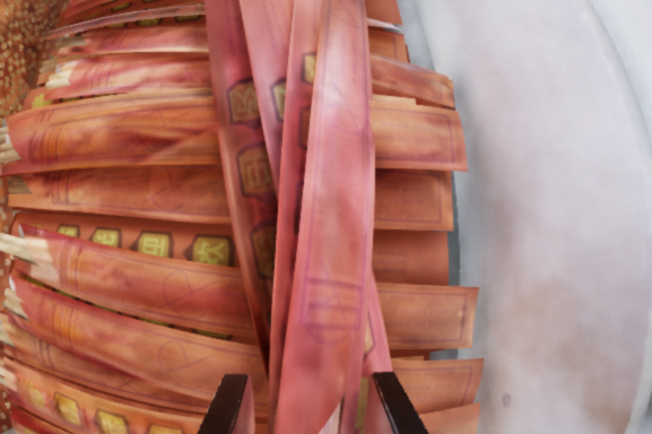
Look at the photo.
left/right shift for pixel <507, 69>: right 0.08 m
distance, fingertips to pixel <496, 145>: 0.11 m
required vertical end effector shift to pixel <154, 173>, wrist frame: up 0.07 m
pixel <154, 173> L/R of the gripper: left
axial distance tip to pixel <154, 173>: 0.05 m
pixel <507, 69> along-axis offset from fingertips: 0.02 m
